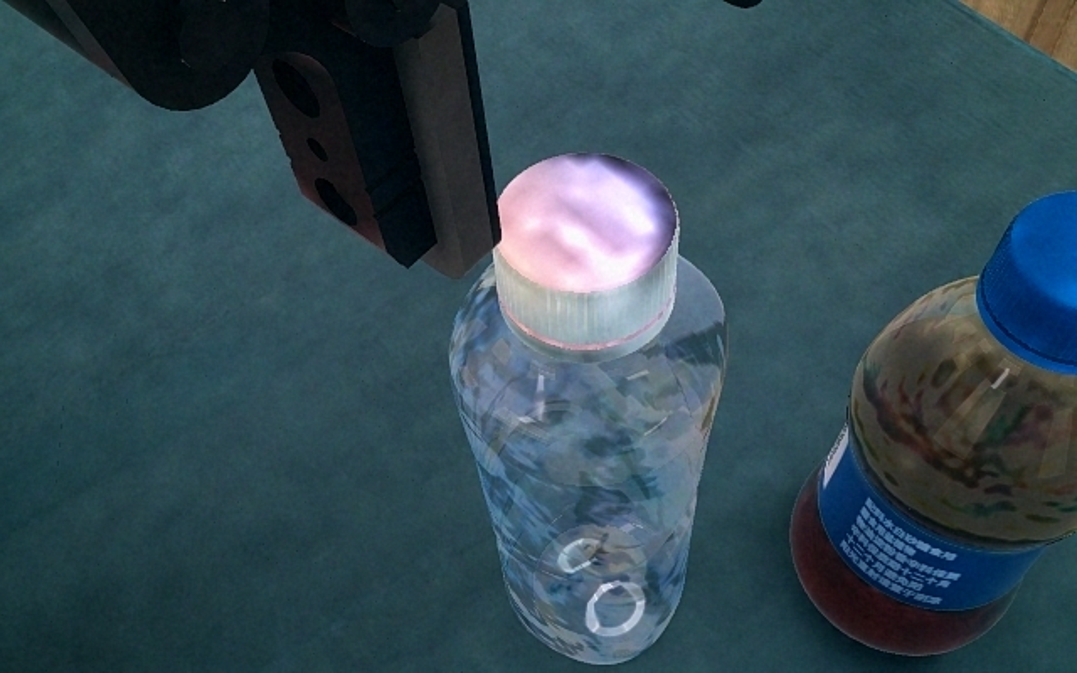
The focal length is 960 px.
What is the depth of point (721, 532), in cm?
31.2
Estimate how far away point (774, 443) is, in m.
0.328
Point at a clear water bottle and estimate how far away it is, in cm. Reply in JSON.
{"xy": [610, 443], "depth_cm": 17.0}
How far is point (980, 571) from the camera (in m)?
0.226
